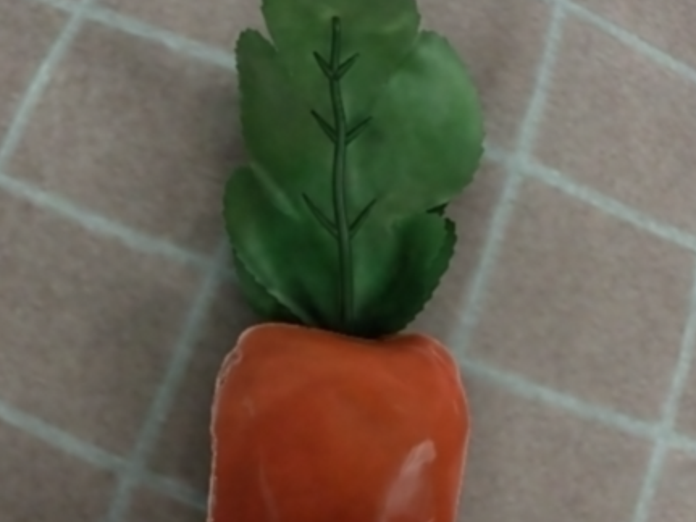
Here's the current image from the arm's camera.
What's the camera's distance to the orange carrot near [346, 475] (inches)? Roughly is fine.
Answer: 4
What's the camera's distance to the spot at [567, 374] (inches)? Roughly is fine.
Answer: 5
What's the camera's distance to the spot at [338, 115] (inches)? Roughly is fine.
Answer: 4
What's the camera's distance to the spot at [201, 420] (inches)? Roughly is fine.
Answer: 5
